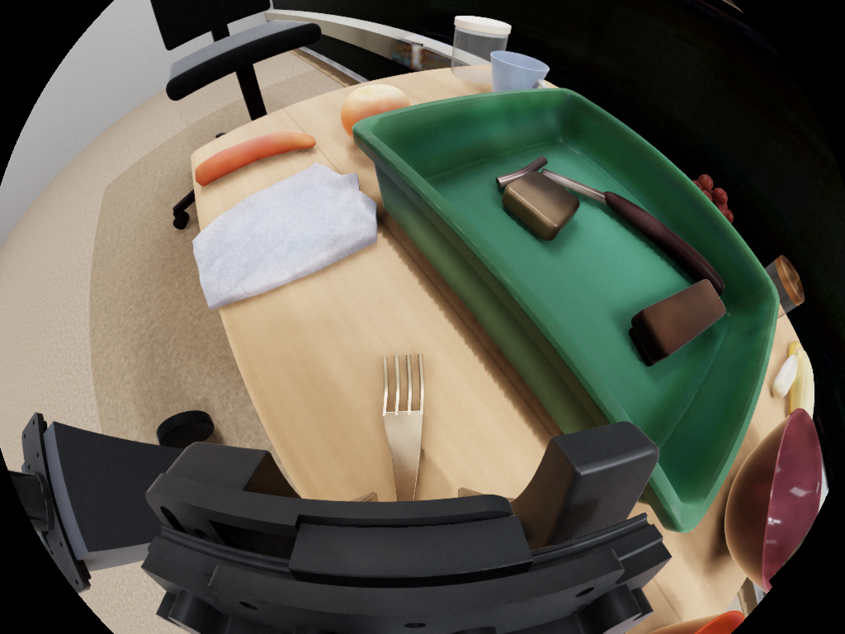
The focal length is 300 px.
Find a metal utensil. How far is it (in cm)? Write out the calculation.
Location: (401, 437)
Edges: (384, 427), (422, 427)
Size in pixels = 422 - 384 = 38 px
True size: about 2.1 cm
Distance from the camera = focal length * true size / size in pixels = 300 * 2.1 / 38 = 16.6 cm
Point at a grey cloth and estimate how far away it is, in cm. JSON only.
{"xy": [252, 253], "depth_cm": 20.4}
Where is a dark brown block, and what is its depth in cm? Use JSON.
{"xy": [649, 331], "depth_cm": 16.8}
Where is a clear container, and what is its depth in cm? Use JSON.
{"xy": [479, 67], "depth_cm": 33.9}
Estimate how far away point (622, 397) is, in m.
0.17
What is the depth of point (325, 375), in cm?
17.5
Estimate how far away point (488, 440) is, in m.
0.16
